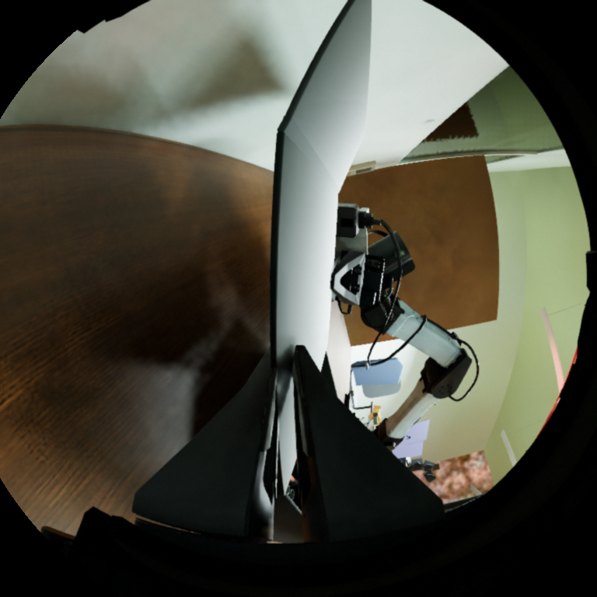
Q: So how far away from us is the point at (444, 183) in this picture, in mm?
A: About 759 mm.
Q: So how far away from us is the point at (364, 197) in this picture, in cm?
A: About 87 cm.
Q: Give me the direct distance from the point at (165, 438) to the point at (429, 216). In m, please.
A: About 1.03 m.
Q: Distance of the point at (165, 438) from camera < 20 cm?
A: Yes.
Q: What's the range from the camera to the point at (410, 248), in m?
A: About 0.91 m.
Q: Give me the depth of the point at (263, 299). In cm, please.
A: About 34 cm.
